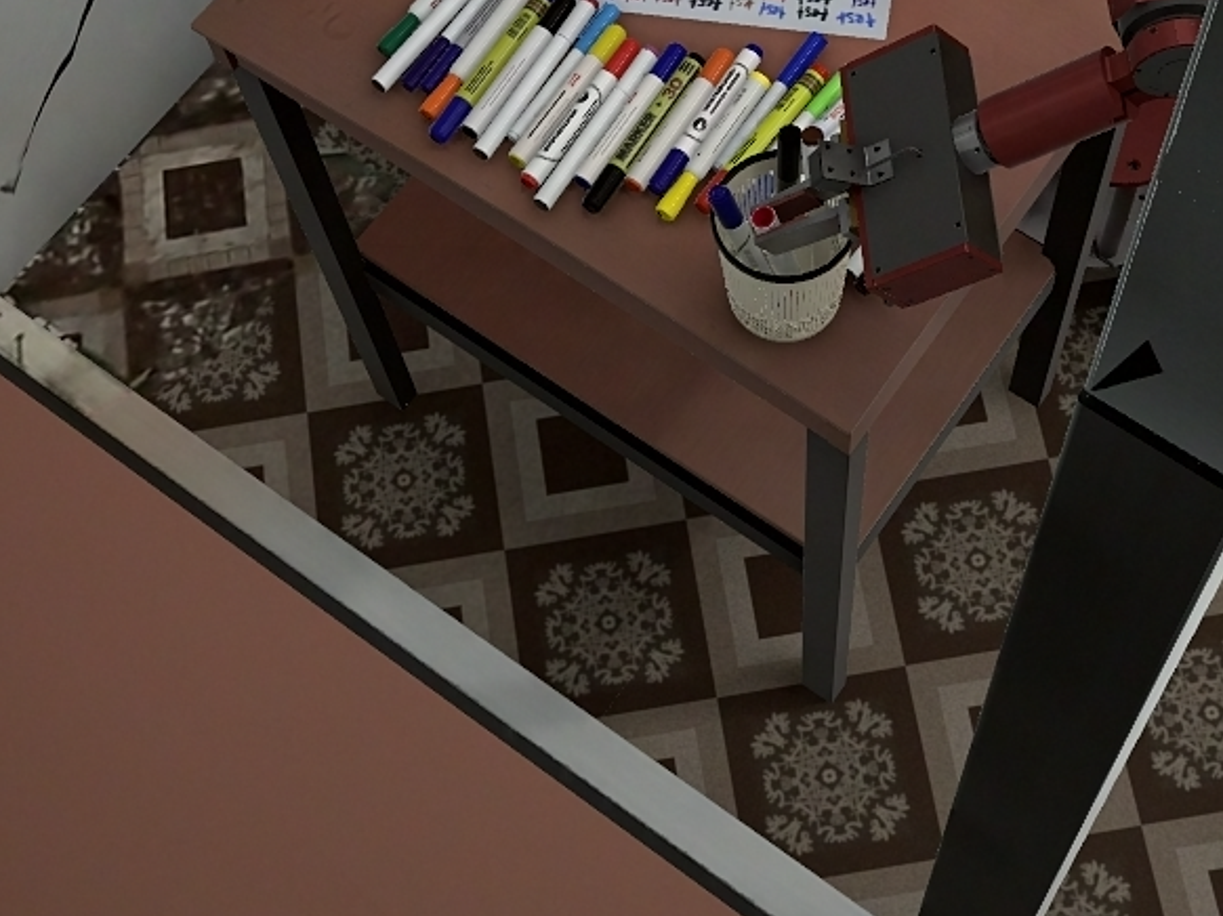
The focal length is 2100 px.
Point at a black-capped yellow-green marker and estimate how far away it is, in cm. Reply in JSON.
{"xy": [669, 101], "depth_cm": 156.3}
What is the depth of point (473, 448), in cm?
229.2
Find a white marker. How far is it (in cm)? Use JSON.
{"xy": [637, 173], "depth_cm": 153.8}
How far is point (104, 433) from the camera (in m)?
2.292
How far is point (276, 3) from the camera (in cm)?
164.3
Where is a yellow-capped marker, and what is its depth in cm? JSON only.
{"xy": [677, 198], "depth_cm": 153.0}
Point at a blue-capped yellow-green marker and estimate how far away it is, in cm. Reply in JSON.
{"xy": [528, 13], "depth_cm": 160.3}
